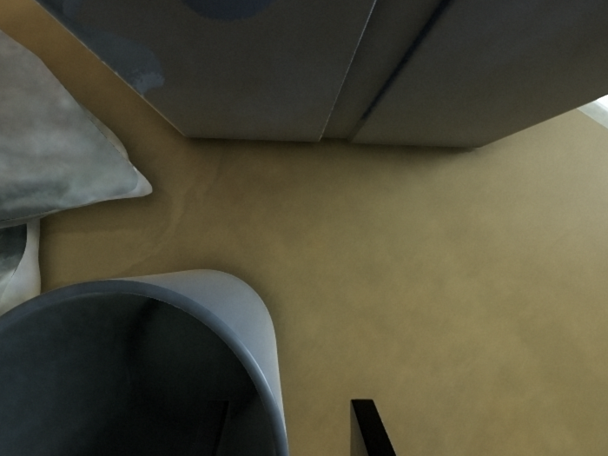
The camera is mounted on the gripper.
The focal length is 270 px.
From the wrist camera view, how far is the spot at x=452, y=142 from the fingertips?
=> 15.8 centimetres
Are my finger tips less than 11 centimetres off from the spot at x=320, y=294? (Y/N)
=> Y
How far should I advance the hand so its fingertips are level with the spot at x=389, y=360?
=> 5.9 centimetres
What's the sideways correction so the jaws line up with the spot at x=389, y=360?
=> Right 5.5 centimetres
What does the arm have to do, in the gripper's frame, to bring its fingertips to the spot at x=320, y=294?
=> Right 1.8 centimetres, then up 1.7 centimetres, then forward 6.5 centimetres
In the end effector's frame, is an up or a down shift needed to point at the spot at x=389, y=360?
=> Down
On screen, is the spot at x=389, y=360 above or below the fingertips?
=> Above
